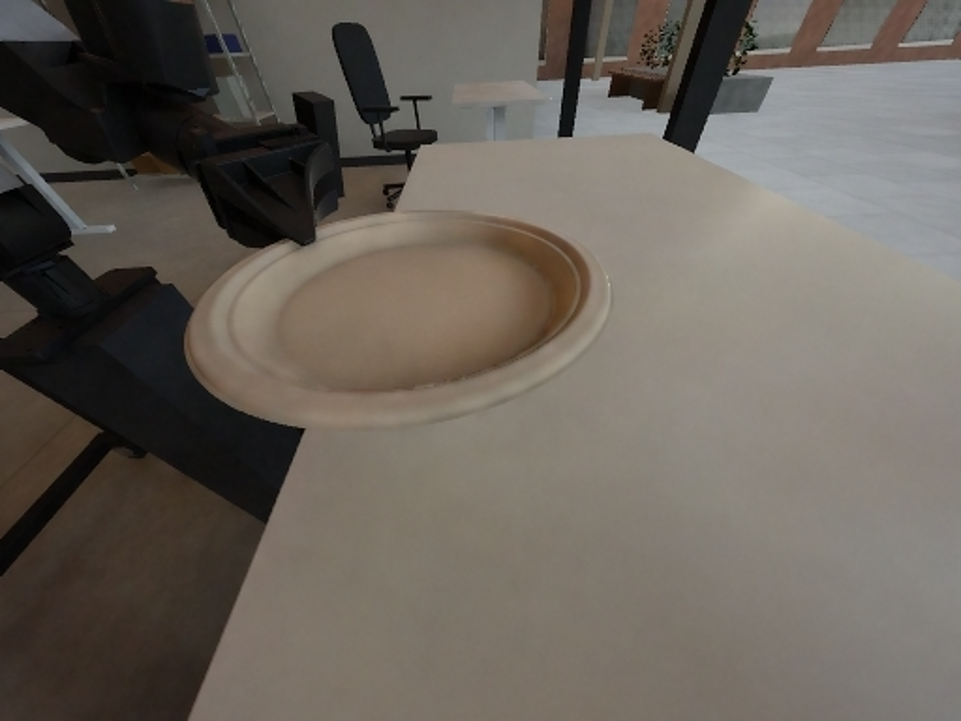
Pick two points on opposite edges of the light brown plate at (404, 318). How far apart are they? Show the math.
Physical size ≈ 19.6 cm
Opposite edges: (184, 346), (613, 293)
Size in pixels = √((613 − 184)² + (346 − 293)²) = 432 px
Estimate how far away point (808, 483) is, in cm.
23.6
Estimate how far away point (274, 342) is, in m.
0.164
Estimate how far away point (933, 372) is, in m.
0.305
